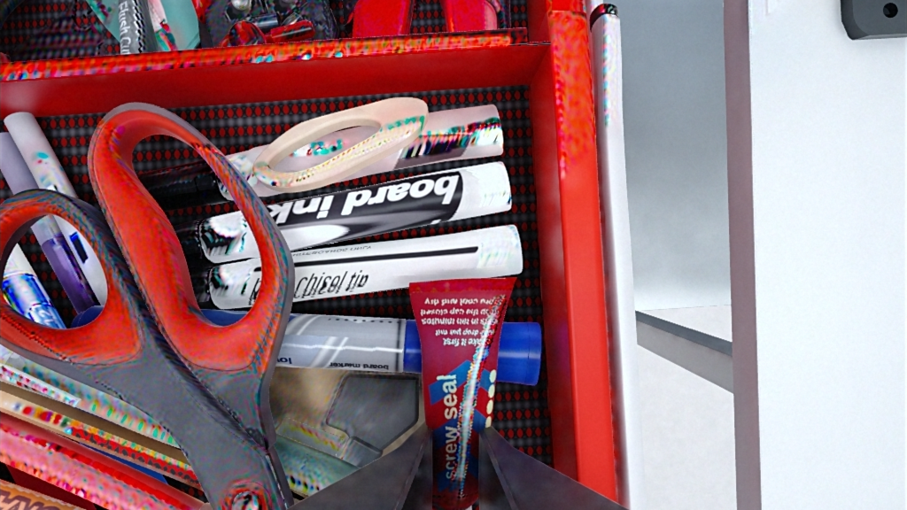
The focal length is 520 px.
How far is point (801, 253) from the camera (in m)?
0.216
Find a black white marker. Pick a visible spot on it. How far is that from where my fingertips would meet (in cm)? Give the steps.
Where the fingertips would meet: pixel (457, 442), depth: about 15.1 cm
Black white marker: pixel (335, 212), depth: about 14.8 cm
Forward = object depth - fingertip depth = 14.8 - 15.1 = -0.3 cm
Right of the fingertips: about -3.5 cm
Down from the fingertips: about -6.6 cm
Straight-line distance = sqrt(forward^2 + right^2 + down^2) = sqrt((-0.3)^2 + (-3.5)^2 + (-6.6)^2) = 7.5 cm
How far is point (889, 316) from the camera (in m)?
0.216
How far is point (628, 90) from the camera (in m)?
0.890
